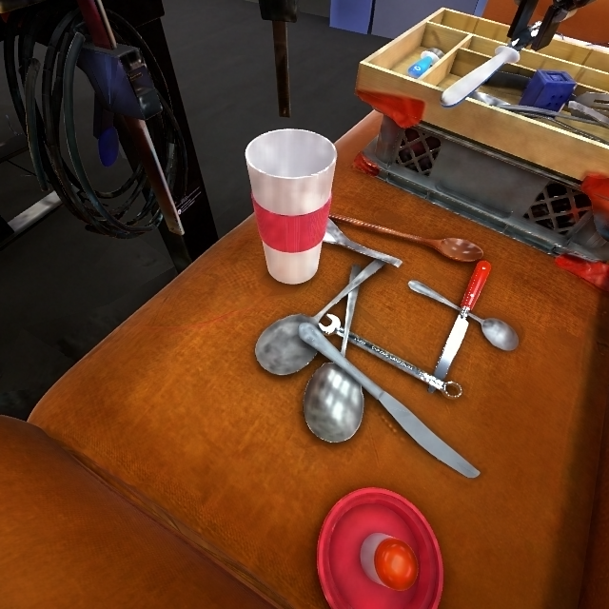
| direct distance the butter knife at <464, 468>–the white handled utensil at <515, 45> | 0.444m. |
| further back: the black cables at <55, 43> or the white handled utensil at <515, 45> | The white handled utensil. |
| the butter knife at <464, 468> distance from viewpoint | 0.321m. |
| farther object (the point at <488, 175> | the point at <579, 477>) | The point at <488, 175>. |
